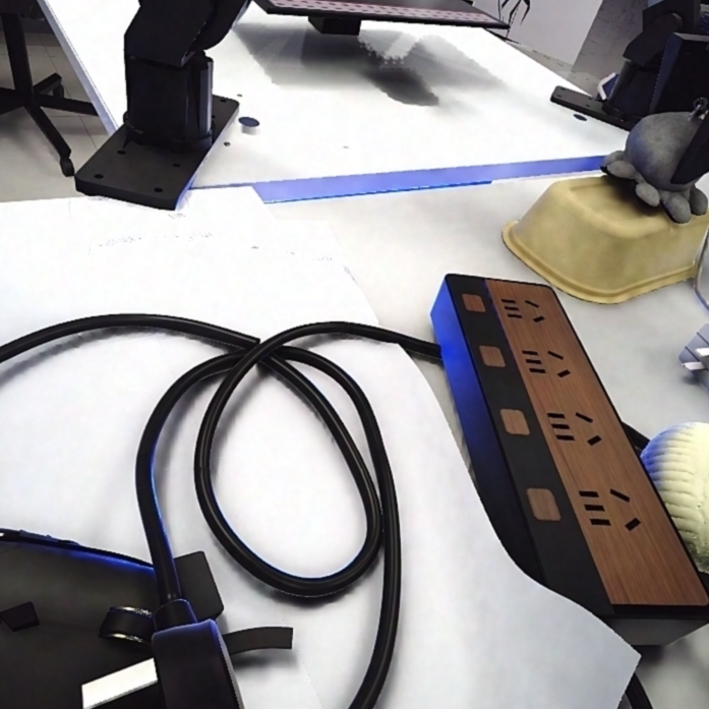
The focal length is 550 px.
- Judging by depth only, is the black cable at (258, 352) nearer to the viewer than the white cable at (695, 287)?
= yep
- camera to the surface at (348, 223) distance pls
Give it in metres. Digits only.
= 0.417
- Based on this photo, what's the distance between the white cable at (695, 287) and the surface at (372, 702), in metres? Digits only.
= 0.428
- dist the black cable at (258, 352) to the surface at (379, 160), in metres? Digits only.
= 0.308
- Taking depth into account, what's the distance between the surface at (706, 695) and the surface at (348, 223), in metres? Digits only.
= 0.337
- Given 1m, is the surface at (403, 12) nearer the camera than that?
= yep
